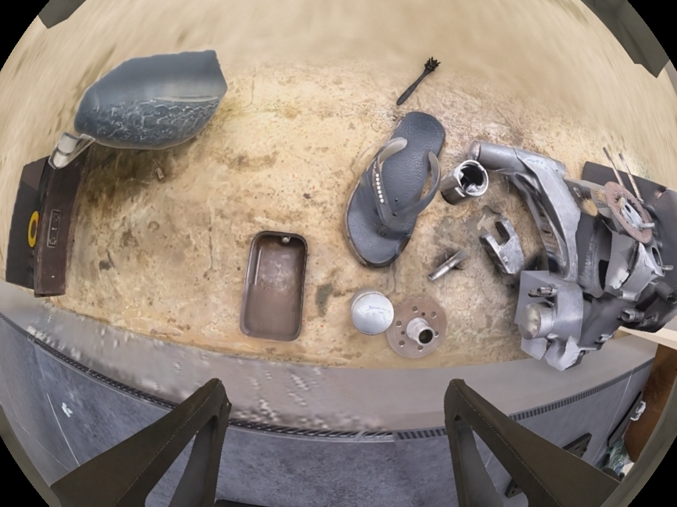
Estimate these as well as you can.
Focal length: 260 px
Prompt: What is the fingertip distance to the brown metal tray seen at (265, 277)?
Response: 33.7 cm, roughly.

Prompt: Before grasping the perforated metal disc seen at (410, 320), should you move the gripper right? (yes/no)
Response: Yes

Prompt: How far is the silver metal cylinder seen at (371, 305) beyond where the jaws currently end, along the gripper axis?
Response: Looks like 22.7 cm.

Prompt: How far in the gripper's pointing direction does the grey flip flop seen at (383, 226) lie beyond the fingertips?
Response: 30.3 cm in the pointing direction.

Prompt: If the hand keeps moving straight where it points, how far until the fingertips are level with the perforated metal disc seen at (410, 320)?
Response: Roughly 26.9 cm.

